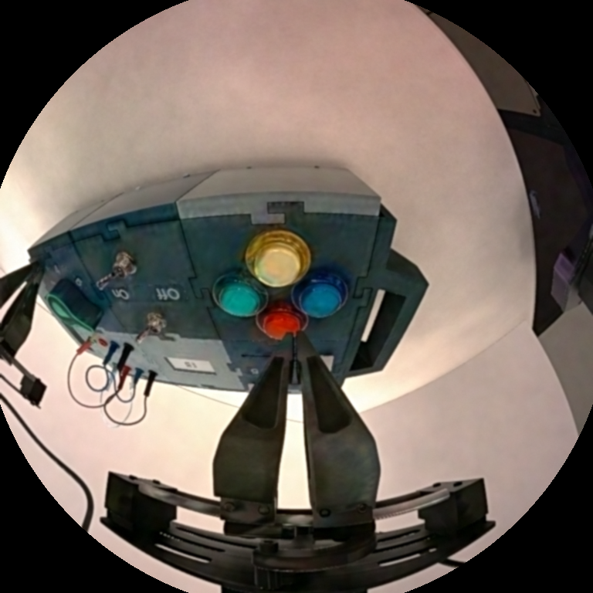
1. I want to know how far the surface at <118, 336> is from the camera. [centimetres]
About 16.6 cm
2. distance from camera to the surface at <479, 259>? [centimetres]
About 20.2 cm
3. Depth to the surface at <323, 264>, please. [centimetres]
About 11.5 cm
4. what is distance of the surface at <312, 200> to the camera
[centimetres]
About 9.1 cm
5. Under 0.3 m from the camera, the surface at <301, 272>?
Yes
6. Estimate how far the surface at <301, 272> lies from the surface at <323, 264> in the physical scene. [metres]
About 0.013 m
